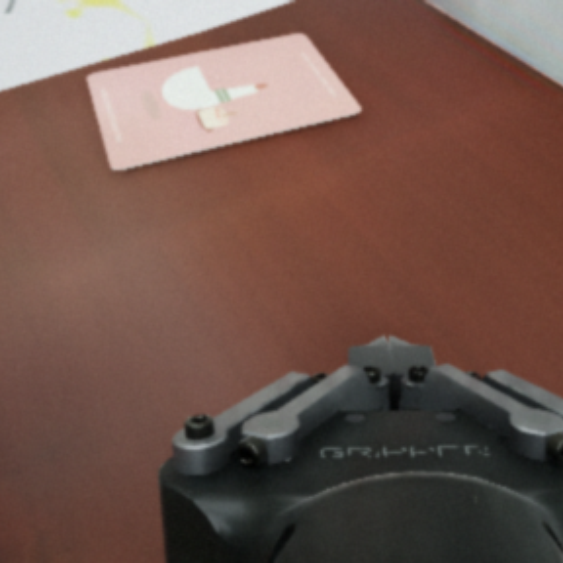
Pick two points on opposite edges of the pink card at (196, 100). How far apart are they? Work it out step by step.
Physical size ≈ 13.2 cm
Edge pixels: (100, 123), (330, 68)
Size in pixels = √((330 − 100)² + (123 − 68)²) = 236 px
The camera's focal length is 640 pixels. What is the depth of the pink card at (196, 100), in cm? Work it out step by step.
Distance from the camera = focal length × physical size / size in pixels = 640 × 13.2 / 236 = 35.8 cm
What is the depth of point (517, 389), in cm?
14.0
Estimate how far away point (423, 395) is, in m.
0.158
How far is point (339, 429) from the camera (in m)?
0.135
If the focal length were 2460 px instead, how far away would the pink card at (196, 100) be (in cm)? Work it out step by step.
Distance from the camera = focal length × physical size / size in pixels = 2460 × 13.2 / 236 = 137.6 cm
